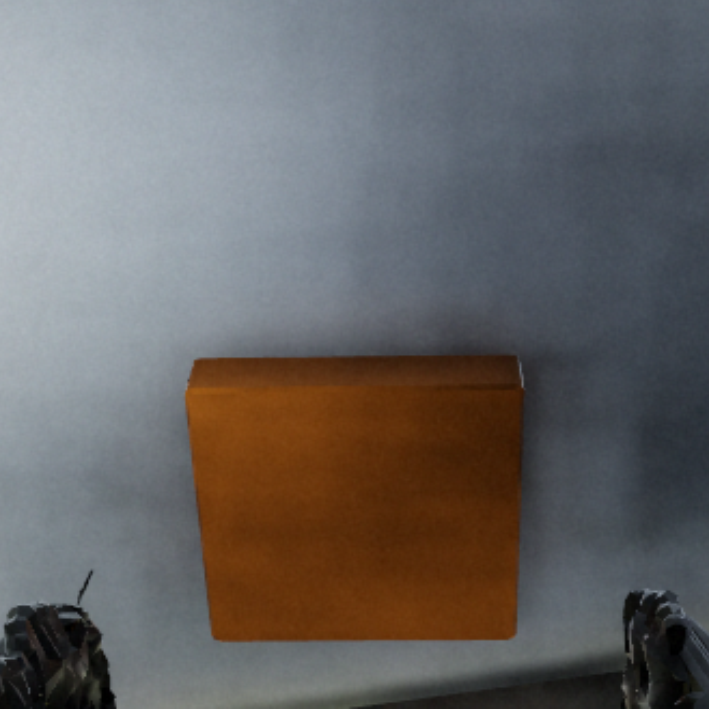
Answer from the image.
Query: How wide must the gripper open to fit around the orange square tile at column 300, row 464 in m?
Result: 0.026 meters
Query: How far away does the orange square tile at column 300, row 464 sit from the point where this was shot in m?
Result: 0.101 meters
